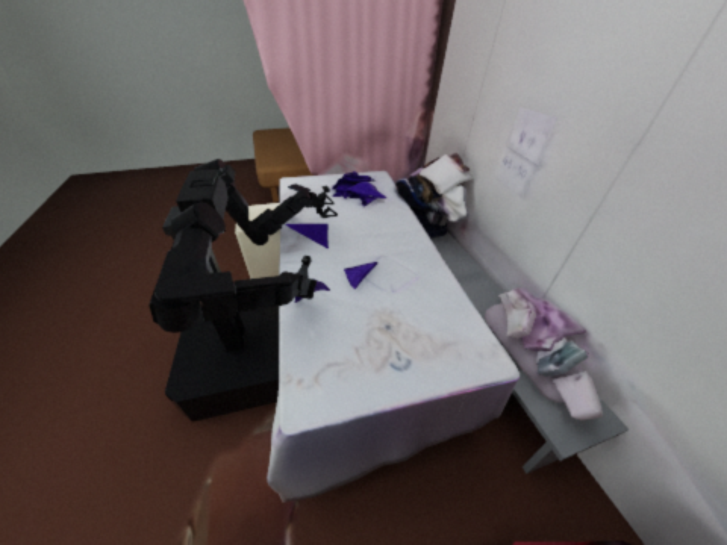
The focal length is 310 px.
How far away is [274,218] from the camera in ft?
5.12

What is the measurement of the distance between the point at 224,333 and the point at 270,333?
24.9cm

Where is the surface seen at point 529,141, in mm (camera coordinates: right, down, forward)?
(829, -655, 1483)

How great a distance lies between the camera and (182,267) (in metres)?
0.83

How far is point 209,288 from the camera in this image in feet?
2.52

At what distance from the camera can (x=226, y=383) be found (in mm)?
1521

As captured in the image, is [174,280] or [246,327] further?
[246,327]

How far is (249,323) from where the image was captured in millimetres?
1809

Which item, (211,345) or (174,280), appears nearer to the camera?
(174,280)

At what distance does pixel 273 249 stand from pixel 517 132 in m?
1.70

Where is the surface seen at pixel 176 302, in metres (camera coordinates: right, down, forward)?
(-0.431, 0.068, 0.730)

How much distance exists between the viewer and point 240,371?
1.57 m

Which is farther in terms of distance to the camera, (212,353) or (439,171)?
(439,171)

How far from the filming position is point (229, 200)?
139.8 centimetres

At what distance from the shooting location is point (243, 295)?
2.710 ft

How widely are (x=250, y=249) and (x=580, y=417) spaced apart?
2.08 metres

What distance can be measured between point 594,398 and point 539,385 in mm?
207
